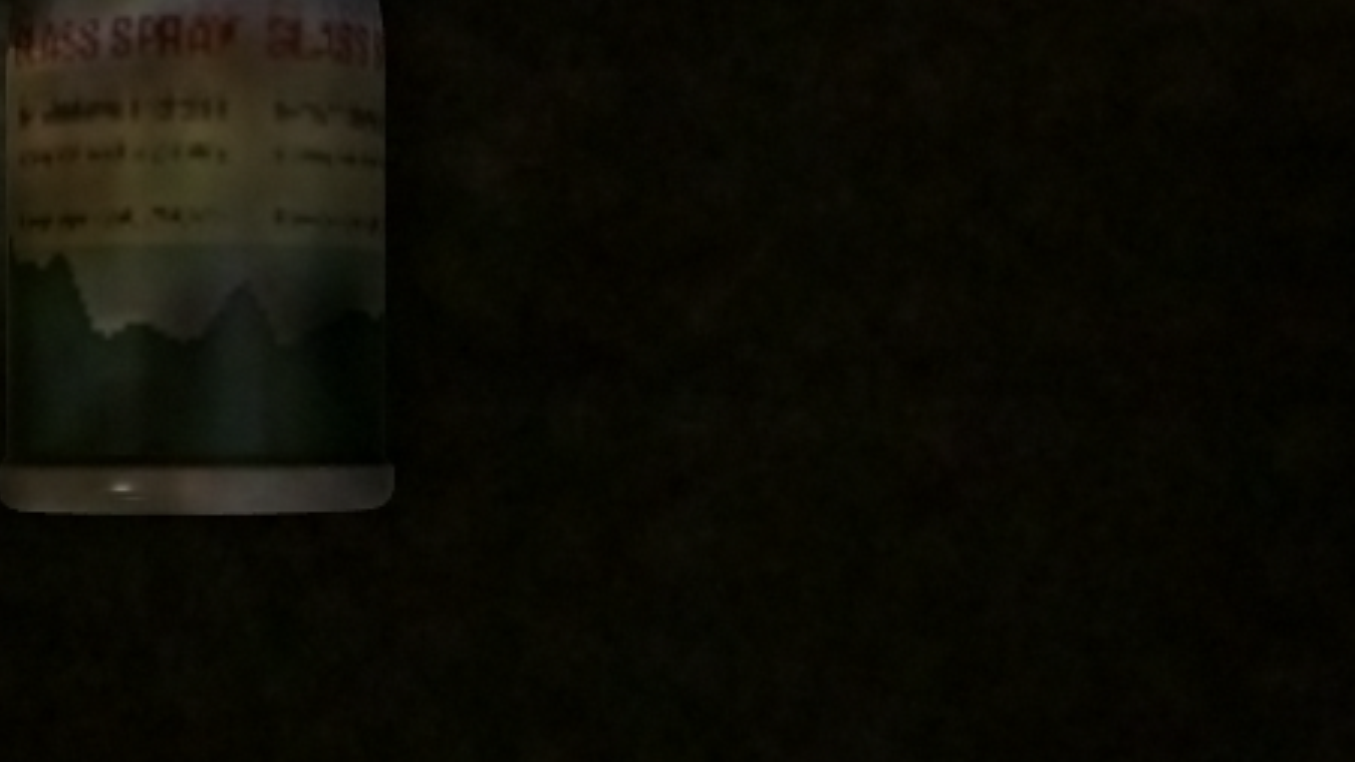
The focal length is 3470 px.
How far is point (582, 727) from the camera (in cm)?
78.2
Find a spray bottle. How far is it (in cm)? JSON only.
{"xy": [133, 197], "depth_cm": 72.6}
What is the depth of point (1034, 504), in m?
0.77
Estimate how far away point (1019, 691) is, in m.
0.76
